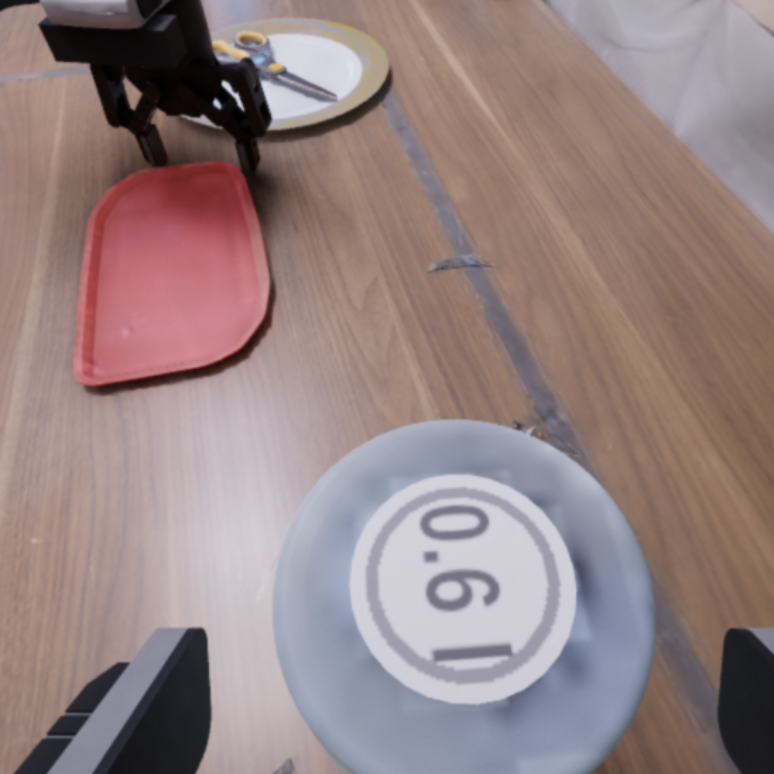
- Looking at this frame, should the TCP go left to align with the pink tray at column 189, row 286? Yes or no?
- yes
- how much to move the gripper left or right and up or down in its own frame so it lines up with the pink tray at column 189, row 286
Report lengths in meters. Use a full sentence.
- In gripper coordinates, pointing the fingers straight at the pink tray at column 189, row 286 calls for a shift of 0.191 m left and 0.065 m up.
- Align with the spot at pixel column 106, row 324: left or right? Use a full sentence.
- To grasp the spot at pixel column 106, row 324, the jaws have to slide left.
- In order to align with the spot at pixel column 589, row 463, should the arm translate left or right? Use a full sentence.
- For alignment with the spot at pixel column 589, row 463, the direction of travel is right.
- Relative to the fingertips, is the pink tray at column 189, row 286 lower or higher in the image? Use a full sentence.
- In the image, the pink tray at column 189, row 286 appears higher than the fingertips.
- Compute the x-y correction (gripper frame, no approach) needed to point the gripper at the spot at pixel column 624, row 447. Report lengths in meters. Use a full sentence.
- Aligning the claw with the spot at pixel column 624, row 447 in the gripper frame takes 0.132 m right and 0.041 m down.
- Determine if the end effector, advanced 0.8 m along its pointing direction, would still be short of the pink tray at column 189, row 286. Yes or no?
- no
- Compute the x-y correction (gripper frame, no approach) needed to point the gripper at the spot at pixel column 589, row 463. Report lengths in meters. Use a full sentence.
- The in-plane displacement from the gripper axis to the spot at pixel column 589, row 463 amounts to 0.107 m right and 0.050 m down.
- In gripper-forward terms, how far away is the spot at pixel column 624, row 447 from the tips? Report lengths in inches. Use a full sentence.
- The remaining forward travel before the fingers are even with the spot at pixel column 624, row 447 is 11.1 in.
